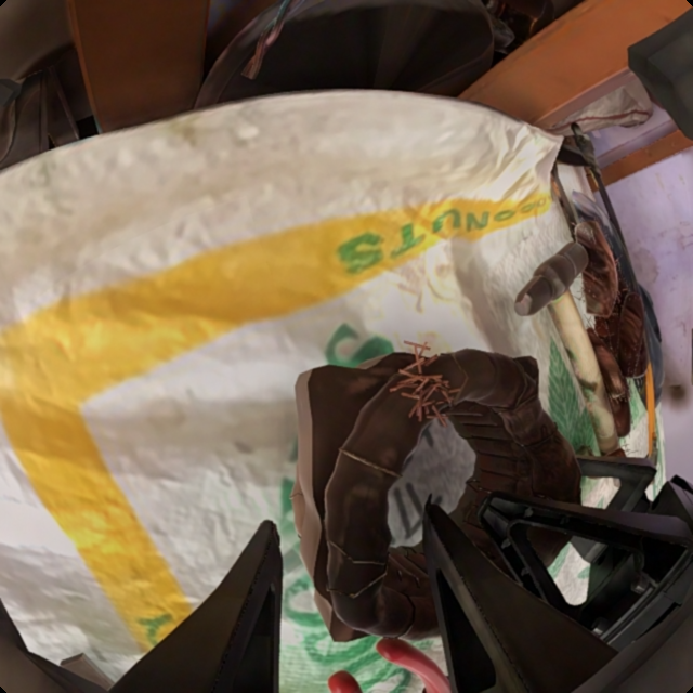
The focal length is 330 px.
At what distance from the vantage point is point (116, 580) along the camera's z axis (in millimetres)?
102

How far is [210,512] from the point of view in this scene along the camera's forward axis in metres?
0.126

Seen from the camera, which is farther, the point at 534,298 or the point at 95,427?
the point at 534,298

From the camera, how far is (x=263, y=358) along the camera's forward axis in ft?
0.452

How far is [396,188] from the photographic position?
0.142 metres

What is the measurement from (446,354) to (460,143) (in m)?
0.099

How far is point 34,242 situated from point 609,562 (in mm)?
275

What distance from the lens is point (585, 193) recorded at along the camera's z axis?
0.300 metres

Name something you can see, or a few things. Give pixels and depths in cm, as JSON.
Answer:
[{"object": "hammer", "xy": [551, 286], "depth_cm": 19.4}]

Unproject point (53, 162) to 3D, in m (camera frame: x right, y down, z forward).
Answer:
(-0.101, -0.063, 0.071)

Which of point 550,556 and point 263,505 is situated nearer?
point 550,556

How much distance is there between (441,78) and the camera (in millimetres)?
158

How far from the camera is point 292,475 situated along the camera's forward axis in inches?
5.65

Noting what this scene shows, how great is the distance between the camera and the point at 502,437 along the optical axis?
13.0 centimetres

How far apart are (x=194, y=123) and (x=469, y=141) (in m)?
0.117

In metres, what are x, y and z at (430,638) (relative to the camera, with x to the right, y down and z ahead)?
(0.030, 0.104, 0.085)

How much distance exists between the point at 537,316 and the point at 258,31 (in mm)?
247

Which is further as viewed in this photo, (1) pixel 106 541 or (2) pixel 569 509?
(1) pixel 106 541
